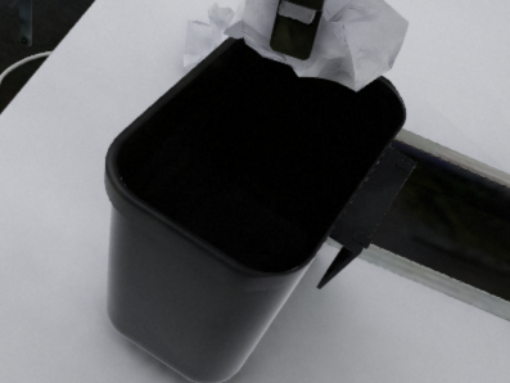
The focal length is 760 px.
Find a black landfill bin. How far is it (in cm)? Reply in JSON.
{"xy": [202, 181], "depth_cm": 57.6}
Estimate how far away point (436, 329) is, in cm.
58.5
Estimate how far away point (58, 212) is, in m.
0.56
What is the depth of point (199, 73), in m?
0.45
